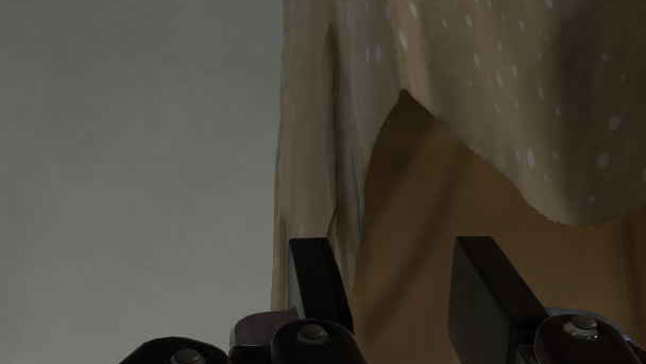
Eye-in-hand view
so is the surface at <497, 128> left of the tool tip or what Answer: No.
For alignment with the surface at <492, 207>, would you move the gripper left or right? Answer: Right, judging by the image.
How far into the scene is the surface at <492, 207>, counting from the camera? Answer: Depth: 0.440 metres.
How far does the surface at <497, 128> lie from the point of view of this shot? Answer: The camera is 0.174 metres from the surface at <497, 128>.
